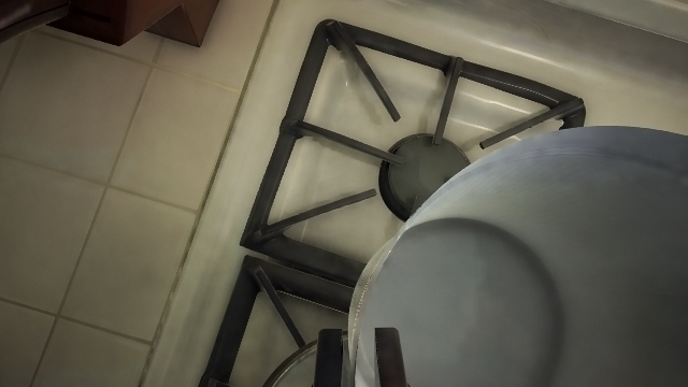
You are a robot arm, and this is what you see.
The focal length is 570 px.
In the photo, the burner grate located at x=263, y=275 is found to the left of the gripper.
The approach depth from the fingertips to the burner grate located at x=263, y=275 is about 11 in.
In the gripper's forward direction, the gap from the tips to the grate located at x=353, y=269 measures 12 in.
